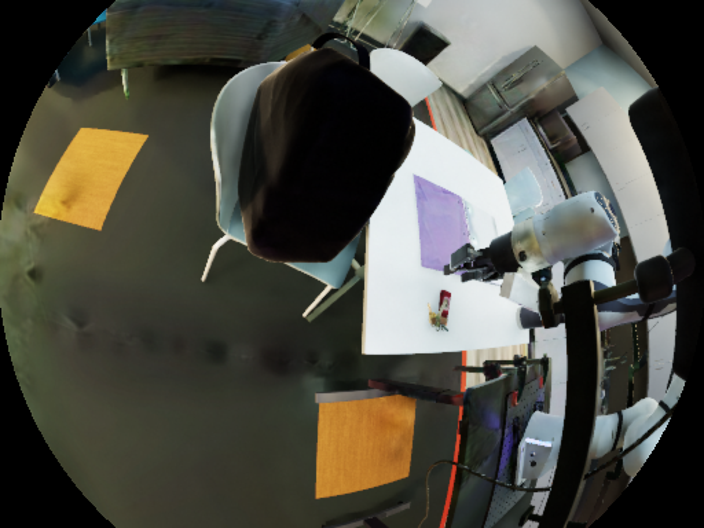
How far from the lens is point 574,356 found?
9.7cm

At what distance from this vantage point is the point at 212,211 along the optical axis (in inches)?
40.60

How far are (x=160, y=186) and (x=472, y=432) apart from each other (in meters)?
1.507

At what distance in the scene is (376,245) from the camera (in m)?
0.495

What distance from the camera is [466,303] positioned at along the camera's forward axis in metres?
0.591

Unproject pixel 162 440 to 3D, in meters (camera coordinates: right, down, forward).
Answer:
(-0.814, 0.761, 0.625)

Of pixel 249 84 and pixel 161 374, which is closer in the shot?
pixel 249 84

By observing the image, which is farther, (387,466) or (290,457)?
(387,466)

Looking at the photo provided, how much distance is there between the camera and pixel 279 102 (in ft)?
1.165

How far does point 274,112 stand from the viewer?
37.5 cm

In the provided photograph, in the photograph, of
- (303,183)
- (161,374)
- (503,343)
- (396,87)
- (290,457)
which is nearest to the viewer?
(303,183)

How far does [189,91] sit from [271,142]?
1.492m

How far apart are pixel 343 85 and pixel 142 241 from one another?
3.611 ft

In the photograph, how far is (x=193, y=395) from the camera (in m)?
0.773

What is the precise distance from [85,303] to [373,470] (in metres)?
1.683

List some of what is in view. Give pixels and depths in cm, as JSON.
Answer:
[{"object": "keys", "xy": [444, 296], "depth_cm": 53.7}, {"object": "black backpack", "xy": [301, 173], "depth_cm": 38.2}]

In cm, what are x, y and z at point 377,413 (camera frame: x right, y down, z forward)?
(13.7, 80.2, 114.0)

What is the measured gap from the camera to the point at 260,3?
0.637 metres
